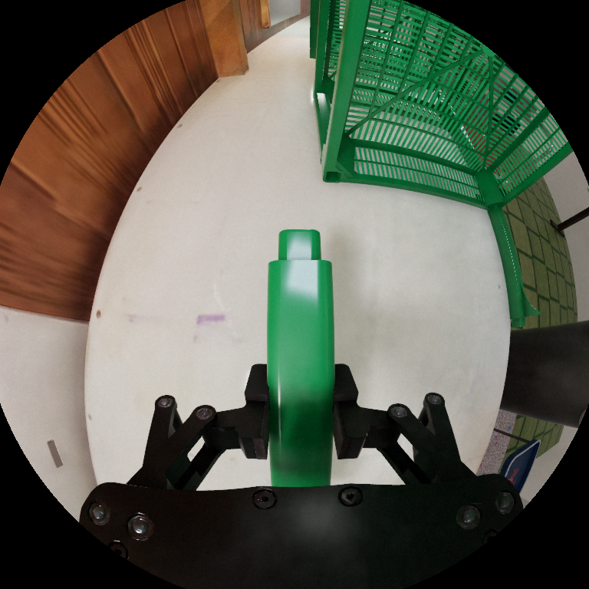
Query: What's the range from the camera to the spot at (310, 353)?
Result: As far as I can tell, the spot at (310, 353) is 67 millimetres from the camera.
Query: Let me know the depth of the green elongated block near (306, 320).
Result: The green elongated block near (306, 320) appears at a camera distance of 69 millimetres.
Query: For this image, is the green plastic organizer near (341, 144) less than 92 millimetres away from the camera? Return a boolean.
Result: False
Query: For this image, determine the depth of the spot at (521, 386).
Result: Relative to the camera, the spot at (521, 386) sits at a depth of 186 millimetres.
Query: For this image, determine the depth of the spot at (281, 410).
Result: The depth of the spot at (281, 410) is 63 millimetres.
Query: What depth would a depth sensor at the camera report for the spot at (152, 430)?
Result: The camera sees the spot at (152, 430) at a depth of 42 millimetres.
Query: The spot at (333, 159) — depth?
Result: Looking through the camera, the spot at (333, 159) is about 182 millimetres away.
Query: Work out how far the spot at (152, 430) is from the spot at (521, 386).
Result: The straight-line distance between the spot at (152, 430) and the spot at (521, 386) is 446 millimetres.
